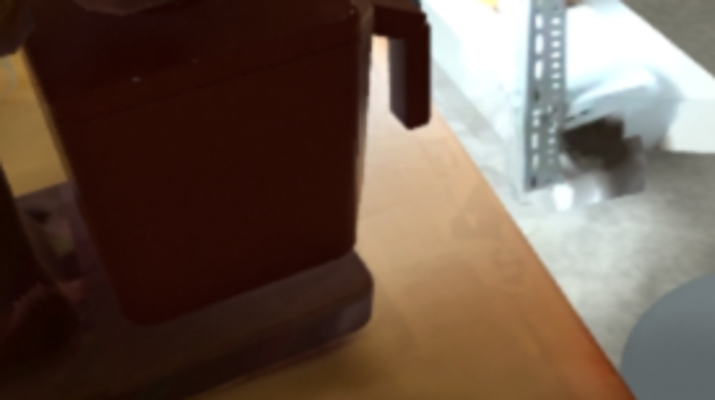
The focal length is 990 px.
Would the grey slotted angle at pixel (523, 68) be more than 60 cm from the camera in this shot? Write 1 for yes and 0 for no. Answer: 1
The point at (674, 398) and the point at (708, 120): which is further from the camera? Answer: The point at (708, 120) is further away.
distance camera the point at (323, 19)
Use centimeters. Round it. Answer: The depth is 31 cm.
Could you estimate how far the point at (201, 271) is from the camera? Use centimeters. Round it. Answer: Its depth is about 35 cm.
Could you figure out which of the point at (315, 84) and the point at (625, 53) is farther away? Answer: The point at (625, 53) is further.
